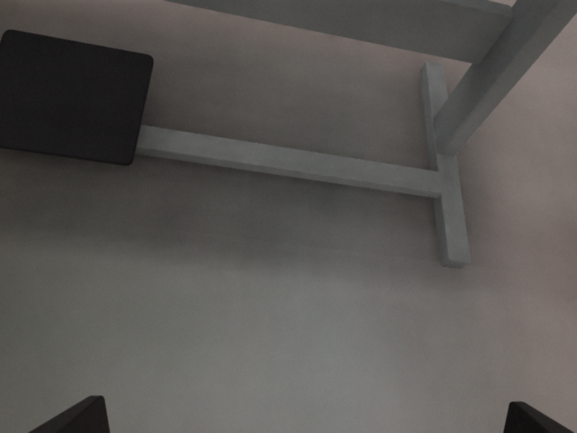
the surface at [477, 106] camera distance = 865 mm
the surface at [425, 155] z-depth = 1035 mm
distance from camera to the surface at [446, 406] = 793 mm
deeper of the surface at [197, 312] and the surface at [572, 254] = The surface at [572, 254]
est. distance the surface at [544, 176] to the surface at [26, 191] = 1055 mm
